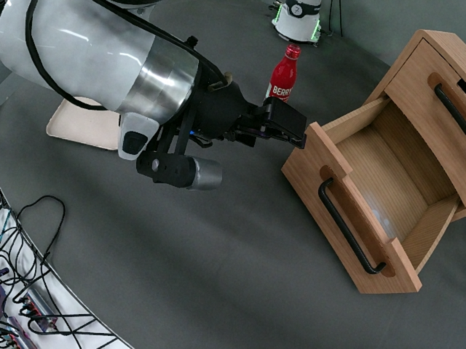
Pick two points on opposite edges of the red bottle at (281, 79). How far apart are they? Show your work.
Real size ≈ 5.0 cm
Edge pixels: (271, 76), (294, 84)
Size in the image = √((294 - 271)² + (84 - 76)²) = 24 px
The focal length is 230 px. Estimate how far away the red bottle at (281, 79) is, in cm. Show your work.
Distance from the camera = focal length · real size / size in the image = 230 · 5.0 / 24 = 47.9 cm
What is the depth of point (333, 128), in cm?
37.6
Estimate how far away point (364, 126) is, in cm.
53.9
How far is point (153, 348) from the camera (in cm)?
31.4
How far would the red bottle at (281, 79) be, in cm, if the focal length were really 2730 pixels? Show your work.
Distance from the camera = focal length · real size / size in the image = 2730 · 5.0 / 24 = 568.8 cm
